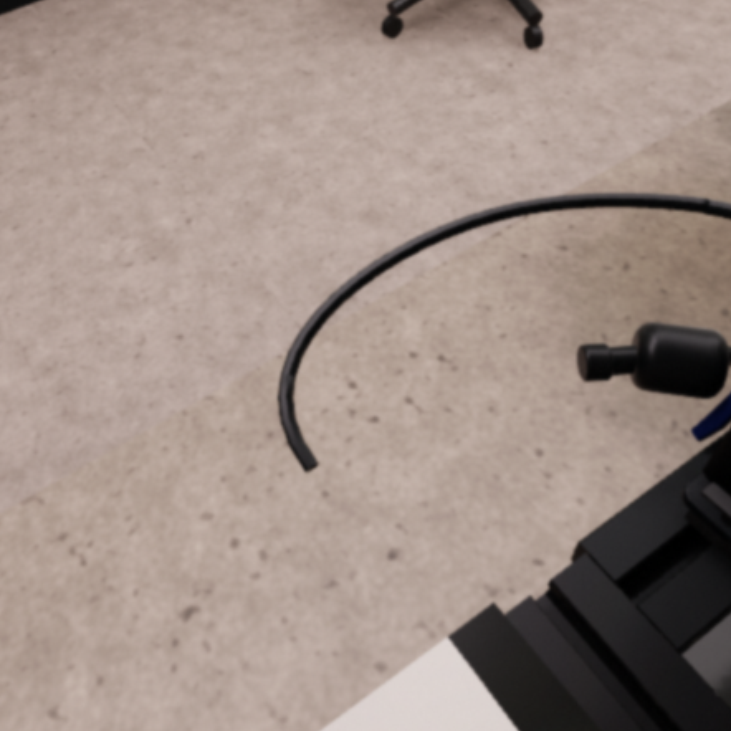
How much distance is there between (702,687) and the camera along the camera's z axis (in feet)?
0.73

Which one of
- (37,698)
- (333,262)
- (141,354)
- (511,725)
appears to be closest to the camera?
(511,725)

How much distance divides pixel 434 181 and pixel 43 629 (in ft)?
3.60

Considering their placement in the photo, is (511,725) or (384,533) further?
(384,533)

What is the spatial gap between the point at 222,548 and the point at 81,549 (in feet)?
0.71

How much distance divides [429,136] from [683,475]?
4.843 feet

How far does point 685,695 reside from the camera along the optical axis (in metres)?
0.22

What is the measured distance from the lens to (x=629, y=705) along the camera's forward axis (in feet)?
0.76

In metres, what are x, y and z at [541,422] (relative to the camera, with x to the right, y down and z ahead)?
(0.277, 0.088, 1.185)

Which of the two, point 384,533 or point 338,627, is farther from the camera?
point 384,533

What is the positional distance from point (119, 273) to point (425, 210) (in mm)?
638

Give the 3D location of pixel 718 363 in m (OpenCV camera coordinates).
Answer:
(0.113, -0.002, 0.243)

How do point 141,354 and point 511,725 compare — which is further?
point 141,354

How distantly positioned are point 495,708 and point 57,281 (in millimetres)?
1398

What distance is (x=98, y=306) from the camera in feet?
4.51

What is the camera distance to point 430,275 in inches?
54.22

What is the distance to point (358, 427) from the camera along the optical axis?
1.19 m

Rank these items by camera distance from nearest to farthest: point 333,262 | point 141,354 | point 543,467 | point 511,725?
point 511,725, point 543,467, point 141,354, point 333,262

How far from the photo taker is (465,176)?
5.050ft

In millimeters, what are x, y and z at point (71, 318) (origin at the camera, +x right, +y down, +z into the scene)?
(-568, -91, 1361)

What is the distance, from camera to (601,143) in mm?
1578

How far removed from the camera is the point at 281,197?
5.023 ft

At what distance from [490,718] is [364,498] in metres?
0.91
